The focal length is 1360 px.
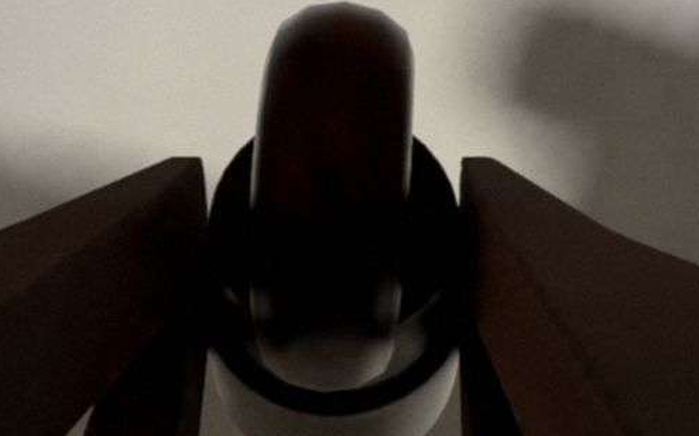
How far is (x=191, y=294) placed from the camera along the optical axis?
0.109m

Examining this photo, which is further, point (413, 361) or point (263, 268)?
point (413, 361)

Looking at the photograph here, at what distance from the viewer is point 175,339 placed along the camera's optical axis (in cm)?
10.6

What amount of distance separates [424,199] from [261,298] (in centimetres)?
1.9

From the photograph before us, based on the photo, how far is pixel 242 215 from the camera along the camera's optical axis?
0.101m

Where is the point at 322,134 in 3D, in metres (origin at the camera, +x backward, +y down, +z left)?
(-0.084, -0.005, 0.002)

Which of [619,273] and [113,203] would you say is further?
[113,203]

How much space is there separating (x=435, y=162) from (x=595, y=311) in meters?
0.041

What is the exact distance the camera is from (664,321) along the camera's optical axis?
0.200 feet

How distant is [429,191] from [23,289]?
0.041 metres

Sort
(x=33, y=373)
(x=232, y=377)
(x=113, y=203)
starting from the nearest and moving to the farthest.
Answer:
(x=33, y=373), (x=113, y=203), (x=232, y=377)

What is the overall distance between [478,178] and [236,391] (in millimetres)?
30

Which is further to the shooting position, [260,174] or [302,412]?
[302,412]

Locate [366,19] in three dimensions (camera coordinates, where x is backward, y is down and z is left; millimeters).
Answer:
(-90, -13, -1)

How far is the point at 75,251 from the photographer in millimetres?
77

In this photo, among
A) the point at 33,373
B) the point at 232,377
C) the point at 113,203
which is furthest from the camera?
the point at 232,377

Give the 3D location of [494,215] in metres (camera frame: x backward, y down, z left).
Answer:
(-0.086, 0.000, -0.009)

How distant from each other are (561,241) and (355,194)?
0.013 meters

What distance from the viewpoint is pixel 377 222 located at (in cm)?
8.4

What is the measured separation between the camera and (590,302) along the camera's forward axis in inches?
2.53

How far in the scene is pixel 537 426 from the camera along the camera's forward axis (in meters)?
0.068

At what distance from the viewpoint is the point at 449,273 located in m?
0.101
